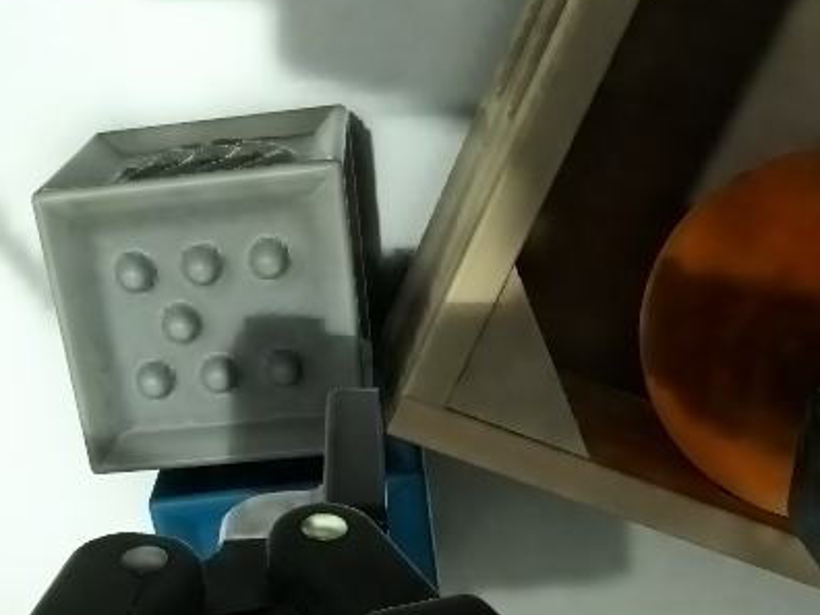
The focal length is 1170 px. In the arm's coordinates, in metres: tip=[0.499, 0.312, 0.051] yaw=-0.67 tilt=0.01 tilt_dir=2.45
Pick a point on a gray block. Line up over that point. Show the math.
Gray block: pixel (150, 268)
Where the gripper would land: (537, 332)
Error right in the image ≈ -0.069 m
Error up in the image ≈ 0.011 m
Image right, in the arm's axes = (cos(yaw), sin(yaw)) = (cos(-0.67), sin(-0.67)) = (0.784, -0.621)
Image up, in the arm's axes = (-sin(yaw), cos(yaw)) = (0.621, 0.784)
Move = error right · image right + error up · image up = -0.069 · (0.784, -0.621) + 0.011 · (0.621, 0.784) = (-0.047, 0.051) m
New position = tip + move = (0.499, 0.312) + (-0.047, 0.051) = (0.452, 0.363) m
Distance to move = √((-0.047)² + 0.051²) = 0.069 m
Lined up already (within 0.02 m)? 0.069 ≥ 0.02, so no
